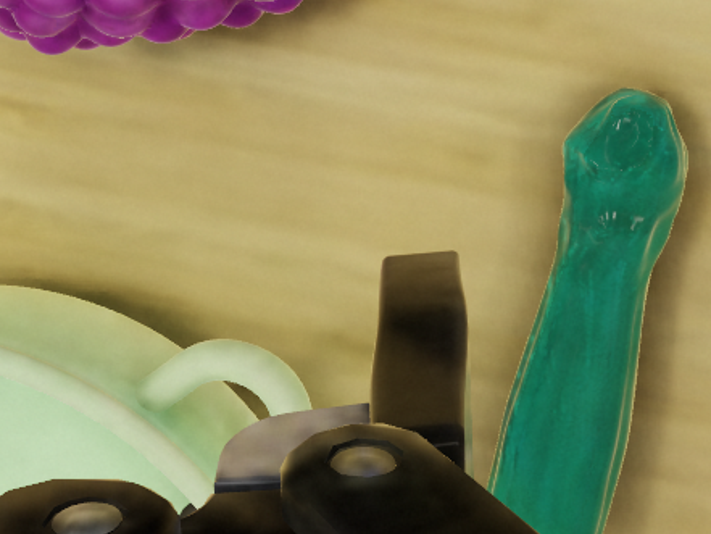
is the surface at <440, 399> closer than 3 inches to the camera No.
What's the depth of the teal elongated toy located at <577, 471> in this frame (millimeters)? I'd say 341 millimeters.
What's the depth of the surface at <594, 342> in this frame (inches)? Close to 13.1 inches.
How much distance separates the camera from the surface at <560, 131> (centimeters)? Its depth is about 34.4 centimeters.
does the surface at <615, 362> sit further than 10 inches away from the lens Yes.
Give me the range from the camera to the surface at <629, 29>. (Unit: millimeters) About 333 millimeters from the camera.
